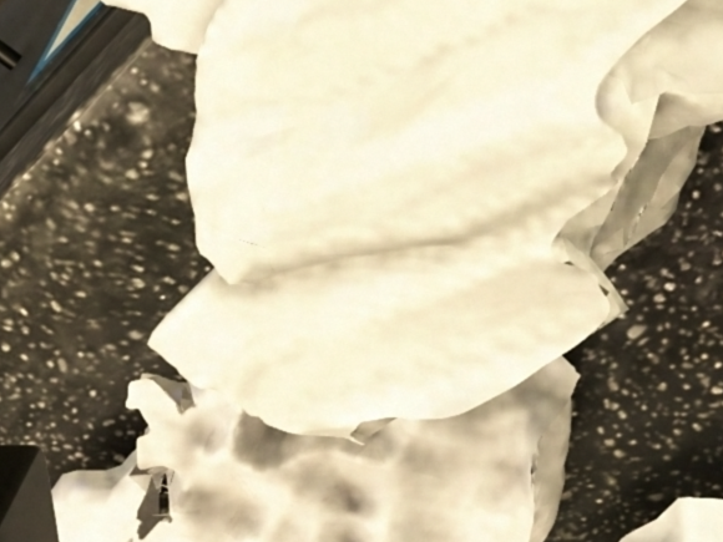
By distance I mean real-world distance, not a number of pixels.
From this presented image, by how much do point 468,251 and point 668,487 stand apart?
0.149 metres

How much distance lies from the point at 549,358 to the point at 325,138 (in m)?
0.051

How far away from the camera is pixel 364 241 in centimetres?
20.0

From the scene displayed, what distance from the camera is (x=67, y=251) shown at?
296 millimetres

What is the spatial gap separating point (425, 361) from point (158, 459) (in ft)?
0.263

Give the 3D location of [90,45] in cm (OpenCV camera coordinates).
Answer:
(-9.5, -7.9, 46.5)

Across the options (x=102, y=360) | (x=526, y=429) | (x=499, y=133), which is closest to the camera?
(x=499, y=133)

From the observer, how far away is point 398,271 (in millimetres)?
206

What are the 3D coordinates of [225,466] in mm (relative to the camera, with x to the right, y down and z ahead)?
(-28, 40, 273)

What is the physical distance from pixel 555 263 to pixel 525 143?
0.020 meters

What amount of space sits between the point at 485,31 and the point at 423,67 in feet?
0.036

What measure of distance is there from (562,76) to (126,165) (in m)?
0.116

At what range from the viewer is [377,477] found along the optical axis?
0.969 ft

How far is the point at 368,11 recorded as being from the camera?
0.649 feet

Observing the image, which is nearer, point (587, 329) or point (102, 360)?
point (587, 329)

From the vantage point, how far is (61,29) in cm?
53.2

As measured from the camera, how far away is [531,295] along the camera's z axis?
0.208 metres

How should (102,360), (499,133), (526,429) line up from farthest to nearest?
(102,360) > (526,429) > (499,133)

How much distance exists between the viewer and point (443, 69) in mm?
199

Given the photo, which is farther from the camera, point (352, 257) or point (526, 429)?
point (526, 429)

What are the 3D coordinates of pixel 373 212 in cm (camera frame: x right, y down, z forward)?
(0.2, -0.9, 19.9)

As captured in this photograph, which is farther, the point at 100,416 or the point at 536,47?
the point at 100,416

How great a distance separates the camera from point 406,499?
0.982 feet
